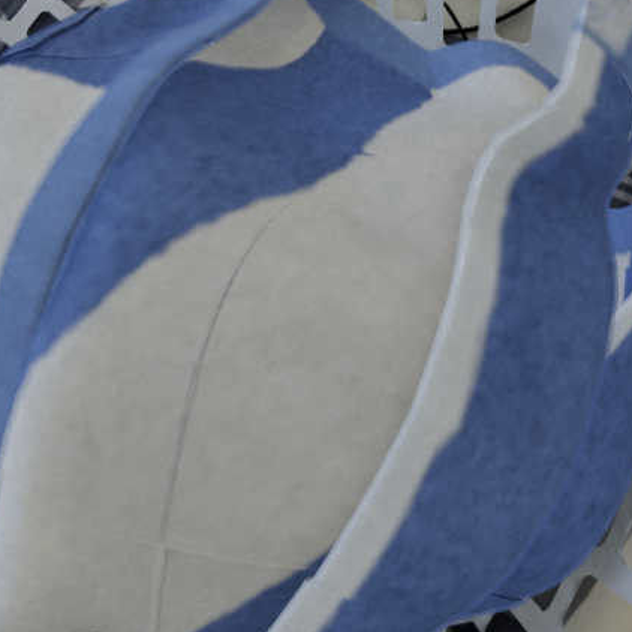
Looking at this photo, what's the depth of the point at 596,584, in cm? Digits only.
16.1
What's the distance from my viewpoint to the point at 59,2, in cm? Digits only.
19.1
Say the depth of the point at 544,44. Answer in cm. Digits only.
20.2
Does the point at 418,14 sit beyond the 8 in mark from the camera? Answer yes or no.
Yes.
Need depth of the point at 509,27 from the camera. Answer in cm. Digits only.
24.4
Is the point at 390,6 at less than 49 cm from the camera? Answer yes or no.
Yes.
